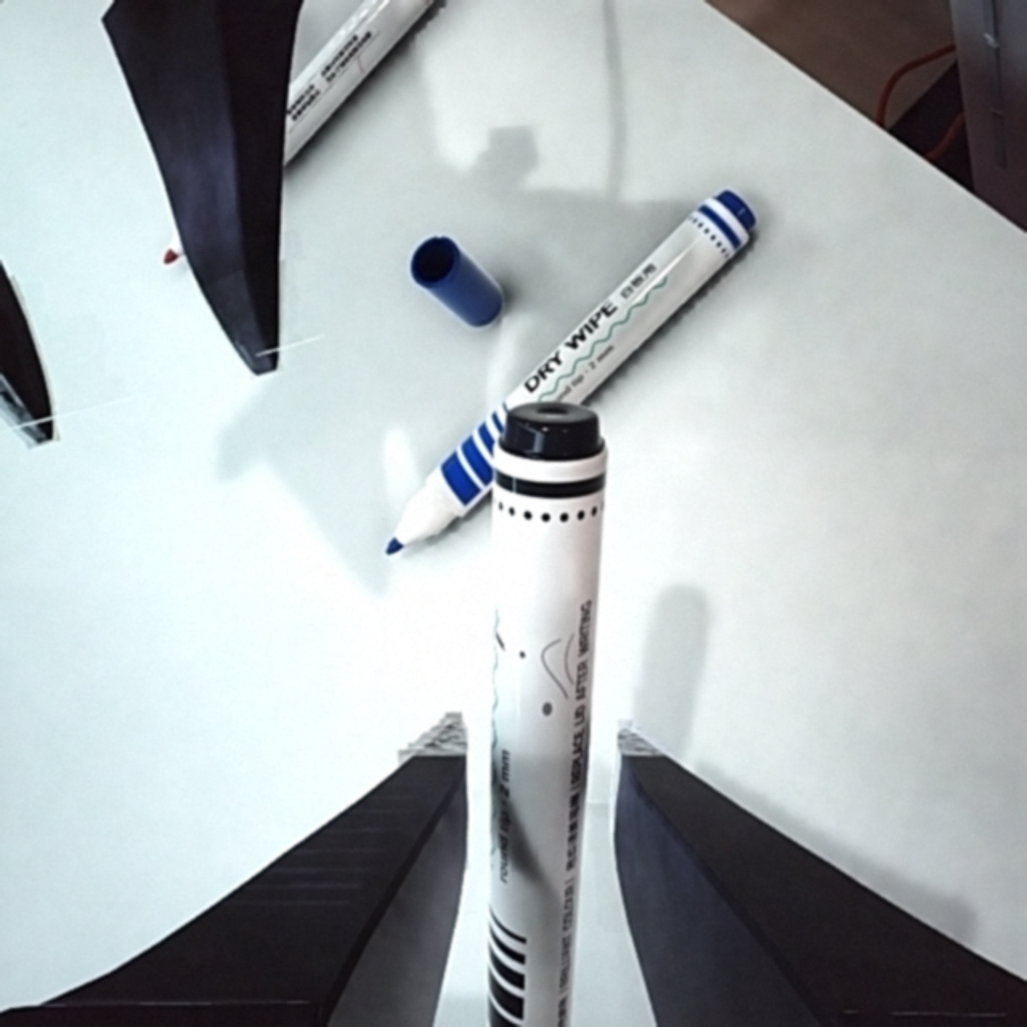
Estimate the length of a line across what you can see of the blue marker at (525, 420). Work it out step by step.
Actual size: about 13.3 cm
Edges: (393, 553), (744, 202)
Size in pixels = sqrt((744 - 393)^2 + (553 - 202)^2) = 496 px
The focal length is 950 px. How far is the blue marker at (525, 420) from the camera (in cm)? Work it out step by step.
Depth = focal length * actual size / size in pixels = 950 * 13.3 / 496 = 25.5 cm
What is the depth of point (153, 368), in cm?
33.3
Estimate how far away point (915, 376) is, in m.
0.232
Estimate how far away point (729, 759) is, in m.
0.233
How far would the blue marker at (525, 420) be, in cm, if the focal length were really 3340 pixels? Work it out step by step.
Depth = focal length * actual size / size in pixels = 3340 * 13.3 / 496 = 89.6 cm
